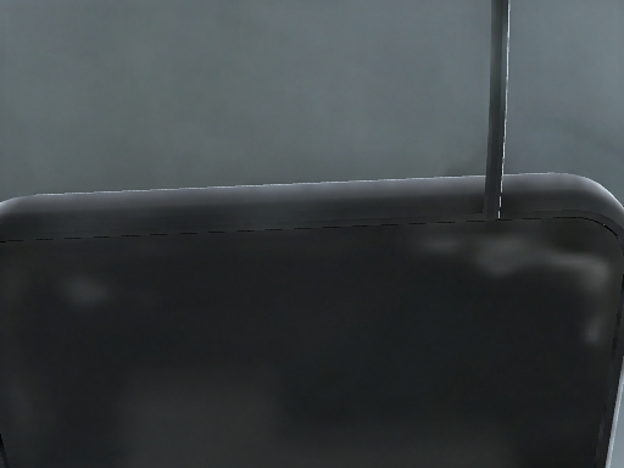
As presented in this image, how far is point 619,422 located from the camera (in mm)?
162

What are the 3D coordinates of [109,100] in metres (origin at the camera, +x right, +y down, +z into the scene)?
(-0.036, -0.024, 0.131)

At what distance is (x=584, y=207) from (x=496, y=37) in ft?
0.068

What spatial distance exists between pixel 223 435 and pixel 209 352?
0.48 inches

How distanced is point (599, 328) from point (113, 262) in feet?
0.183

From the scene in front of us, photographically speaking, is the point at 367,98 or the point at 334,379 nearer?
the point at 334,379

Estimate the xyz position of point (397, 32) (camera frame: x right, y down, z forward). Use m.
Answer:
(0.015, -0.035, 0.128)

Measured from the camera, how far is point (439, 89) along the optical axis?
0.132 meters

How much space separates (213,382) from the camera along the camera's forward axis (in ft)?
0.291

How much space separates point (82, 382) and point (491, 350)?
4.9 centimetres

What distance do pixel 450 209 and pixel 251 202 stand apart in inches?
0.85

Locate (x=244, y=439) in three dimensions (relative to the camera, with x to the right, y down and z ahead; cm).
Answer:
(-0.8, 2.6, 9.2)

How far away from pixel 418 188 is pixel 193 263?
0.087ft

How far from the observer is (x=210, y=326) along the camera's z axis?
0.281ft

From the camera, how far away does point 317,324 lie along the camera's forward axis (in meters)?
0.086

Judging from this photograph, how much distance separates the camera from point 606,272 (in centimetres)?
8.3

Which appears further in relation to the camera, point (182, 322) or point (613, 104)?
point (613, 104)

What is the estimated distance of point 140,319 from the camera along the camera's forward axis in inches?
3.35

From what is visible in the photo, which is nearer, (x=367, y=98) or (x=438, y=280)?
(x=438, y=280)

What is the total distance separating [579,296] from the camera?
0.277 feet

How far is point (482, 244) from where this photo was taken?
0.082 m
